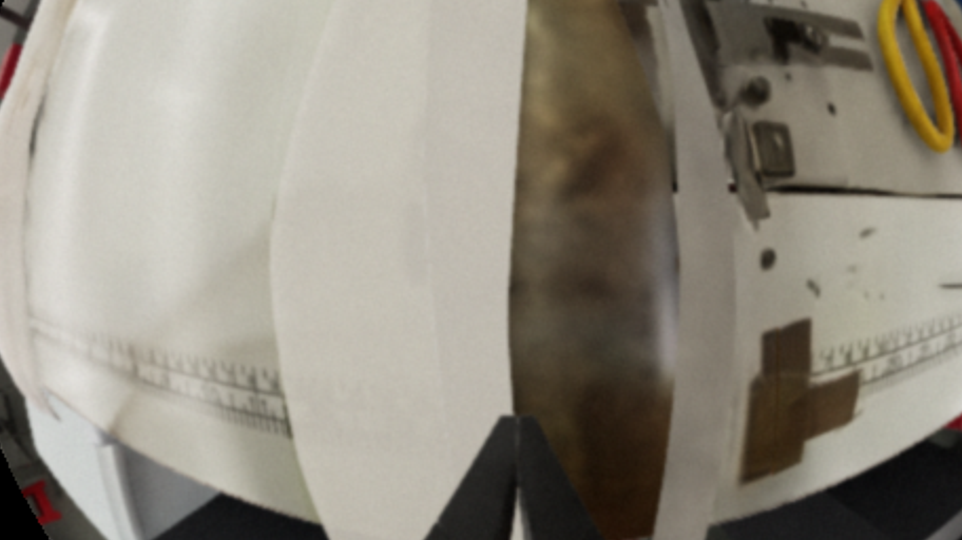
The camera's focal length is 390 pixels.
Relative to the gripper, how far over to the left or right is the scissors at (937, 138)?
From here, 6.9 in right.
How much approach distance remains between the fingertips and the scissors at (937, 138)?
1.6 in more.
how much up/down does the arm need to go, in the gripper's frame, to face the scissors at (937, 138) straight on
Looks like 3.0 in up.
